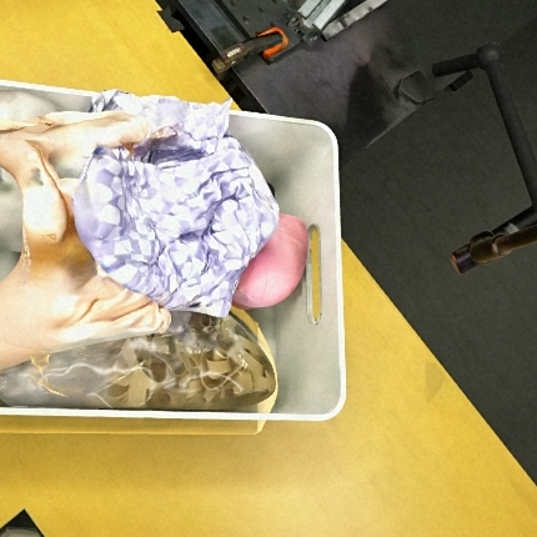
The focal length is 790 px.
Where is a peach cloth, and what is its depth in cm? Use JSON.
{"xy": [68, 280], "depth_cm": 62.6}
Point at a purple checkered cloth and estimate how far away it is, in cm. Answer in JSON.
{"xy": [150, 225], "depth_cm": 68.2}
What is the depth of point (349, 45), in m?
1.038
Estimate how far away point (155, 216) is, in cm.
69.4
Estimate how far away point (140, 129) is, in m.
0.689
